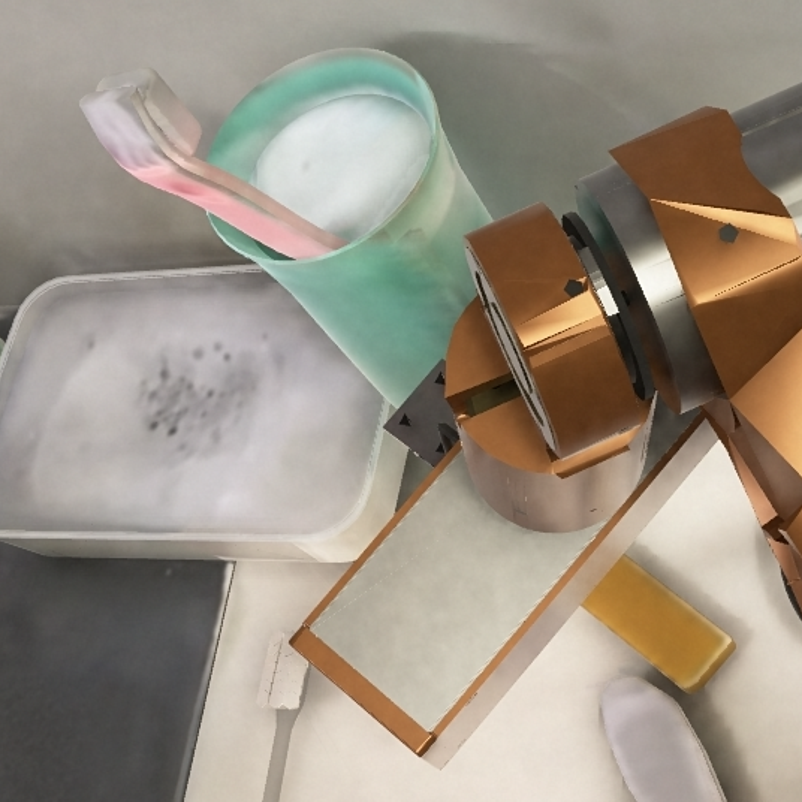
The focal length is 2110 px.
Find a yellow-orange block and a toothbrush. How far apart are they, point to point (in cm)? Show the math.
Yellow-orange block: at (696, 660), depth ~ 69.9 cm
Toothbrush: at (277, 686), depth ~ 74.8 cm
Difference across the image ~ 14.2 cm
Depth difference = 74.8 - 69.9 = 4.9 cm
Distance = sqrt(difference across the image**2 + depth difference**2) = sqrt(14.2**2 + 4.9**2) = 15.0 cm
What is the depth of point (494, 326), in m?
0.414
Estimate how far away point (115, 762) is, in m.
0.777
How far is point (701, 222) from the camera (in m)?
0.375
